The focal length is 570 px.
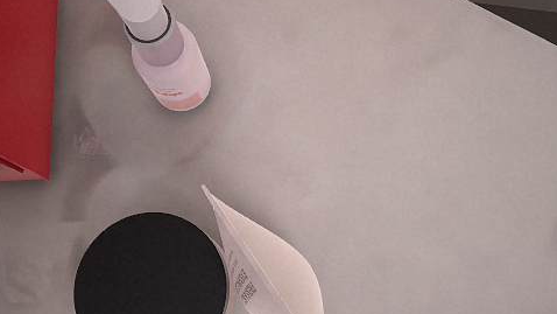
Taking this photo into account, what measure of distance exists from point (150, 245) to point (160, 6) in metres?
0.12

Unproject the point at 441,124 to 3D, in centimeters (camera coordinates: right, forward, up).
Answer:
(10.2, 36.3, 2.0)

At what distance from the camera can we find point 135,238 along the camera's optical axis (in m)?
0.30

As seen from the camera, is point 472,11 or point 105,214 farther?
point 472,11

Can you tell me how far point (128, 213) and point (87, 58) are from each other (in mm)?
108

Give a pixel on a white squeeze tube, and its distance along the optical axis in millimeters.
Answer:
(286,297), 189 millimeters

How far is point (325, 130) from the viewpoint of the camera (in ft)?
1.20

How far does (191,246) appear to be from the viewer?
0.30 metres

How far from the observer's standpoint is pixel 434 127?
1.188 feet

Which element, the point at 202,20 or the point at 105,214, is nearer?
the point at 105,214

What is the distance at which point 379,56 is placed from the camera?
0.38 metres

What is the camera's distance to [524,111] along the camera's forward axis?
36.3cm

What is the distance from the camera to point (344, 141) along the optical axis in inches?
14.25

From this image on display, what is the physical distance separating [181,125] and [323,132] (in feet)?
0.30

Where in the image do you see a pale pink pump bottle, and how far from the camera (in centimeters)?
(184,79), 32.5 centimeters

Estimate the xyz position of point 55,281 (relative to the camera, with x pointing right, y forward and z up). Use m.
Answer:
(-0.136, 0.347, -0.076)

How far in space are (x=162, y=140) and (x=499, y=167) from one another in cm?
21.1

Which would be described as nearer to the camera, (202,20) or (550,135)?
(550,135)

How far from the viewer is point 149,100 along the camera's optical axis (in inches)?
14.68
